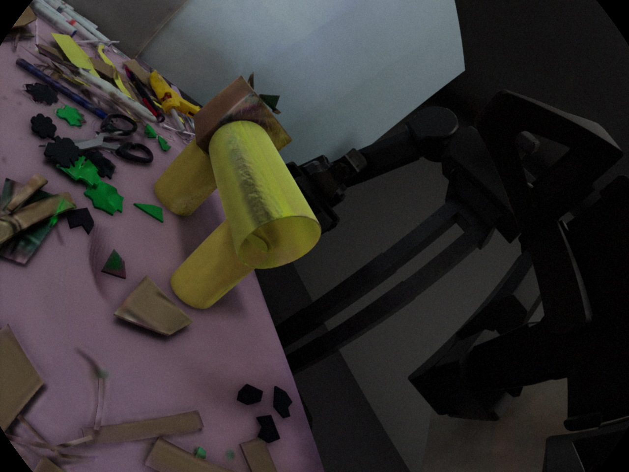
<question>Find the depth of the black handled scissors at (122, 151).</question>
<answer>0.185 m</answer>
<question>Find the depth of the narrow cardboard strip at (186, 421).</question>
<answer>0.099 m</answer>
<question>Find the depth of the spot at pixel (485, 196).</question>
<answer>0.457 m</answer>
<question>Find the depth of the yellow tube animal at (243, 127).</question>
<answer>0.185 m</answer>
<question>Find the depth of the spot at pixel (542, 347).</question>
<answer>0.125 m</answer>
<question>Find the depth of the spot at pixel (462, 242).</question>
<answer>0.550 m</answer>
